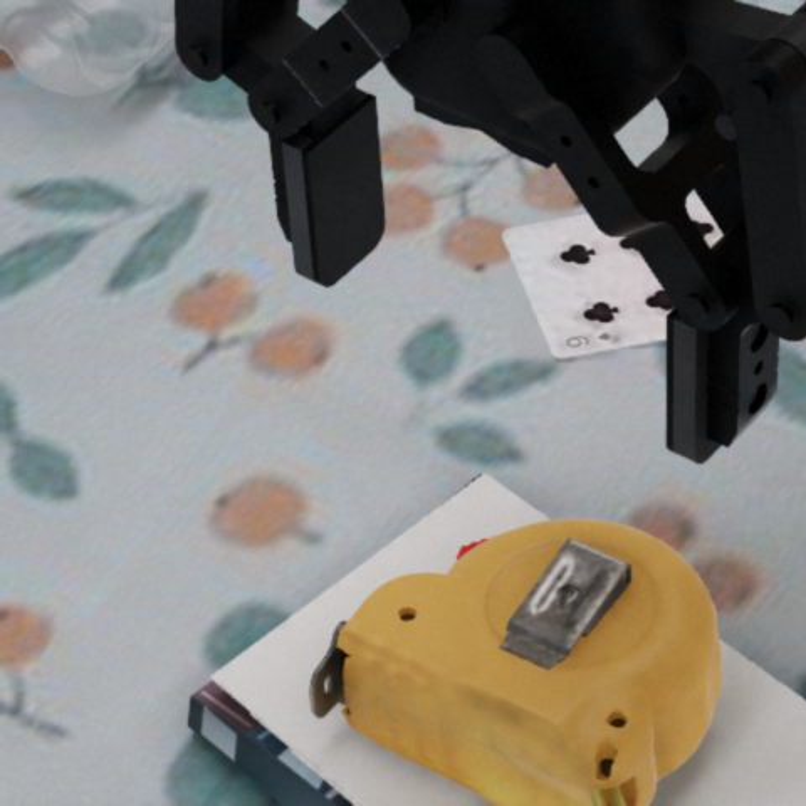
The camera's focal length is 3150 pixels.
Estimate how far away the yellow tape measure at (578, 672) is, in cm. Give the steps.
Real size ≈ 7.8 cm
Opposite edges: (391, 581), (705, 734)
Size in the image = sqrt((705 - 391)^2 + (734 - 581)^2) = 349 px
Depth = focal length * real size / size in the image = 3150 * 7.8 / 349 = 70.4 cm
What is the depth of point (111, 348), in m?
0.844
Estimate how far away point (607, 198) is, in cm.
56.4
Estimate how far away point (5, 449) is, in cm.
81.7
